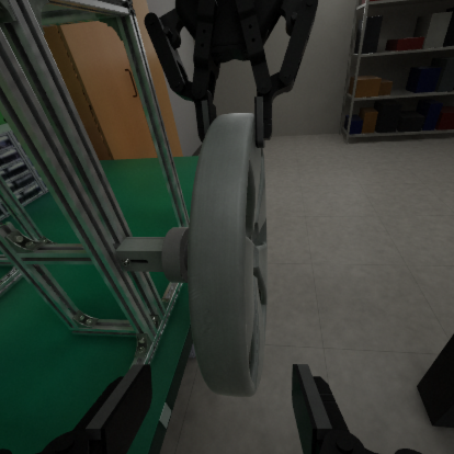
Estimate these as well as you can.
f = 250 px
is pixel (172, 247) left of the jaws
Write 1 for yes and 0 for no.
1
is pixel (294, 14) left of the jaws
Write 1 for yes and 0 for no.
0
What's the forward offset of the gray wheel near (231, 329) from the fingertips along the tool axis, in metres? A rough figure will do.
0.04 metres
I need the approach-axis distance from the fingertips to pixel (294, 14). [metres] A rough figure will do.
0.09 metres
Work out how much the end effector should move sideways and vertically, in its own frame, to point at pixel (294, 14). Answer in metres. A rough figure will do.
right 0.05 metres and up 0.22 metres
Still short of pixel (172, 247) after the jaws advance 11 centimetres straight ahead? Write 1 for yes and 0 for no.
1
